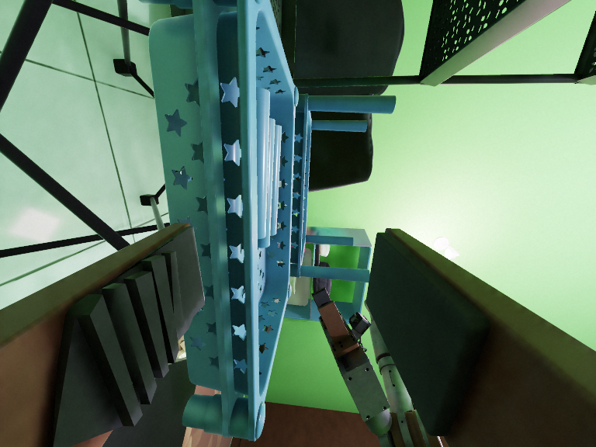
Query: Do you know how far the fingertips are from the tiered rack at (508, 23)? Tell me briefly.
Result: About 12.6 inches.
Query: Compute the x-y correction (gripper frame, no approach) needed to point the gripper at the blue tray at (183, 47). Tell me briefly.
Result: 2.0 inches to the left and 3.2 inches up.
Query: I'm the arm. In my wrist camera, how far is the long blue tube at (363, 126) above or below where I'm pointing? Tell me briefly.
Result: 3.3 inches up in the wrist view.
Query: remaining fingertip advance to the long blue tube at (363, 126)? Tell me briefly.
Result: 16.3 inches in the pointing direction.
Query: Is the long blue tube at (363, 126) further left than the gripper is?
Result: nope
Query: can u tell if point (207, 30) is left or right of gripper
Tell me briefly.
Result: I'm going with left.
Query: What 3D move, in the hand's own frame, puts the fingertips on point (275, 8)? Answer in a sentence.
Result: Shift 1.0 inches to the left, 9.3 inches up and 13.4 inches forward.
